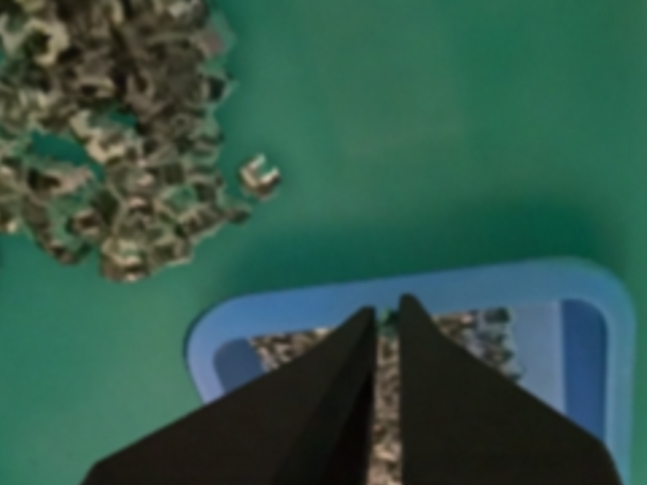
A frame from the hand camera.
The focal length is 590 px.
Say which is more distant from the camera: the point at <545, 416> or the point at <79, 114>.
The point at <79, 114>, I'd say.

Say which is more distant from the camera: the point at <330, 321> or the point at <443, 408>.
The point at <330, 321>, I'd say.

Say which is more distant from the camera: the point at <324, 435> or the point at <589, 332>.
The point at <589, 332>, I'd say.

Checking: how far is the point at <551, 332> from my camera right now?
The depth is 6.4 inches.

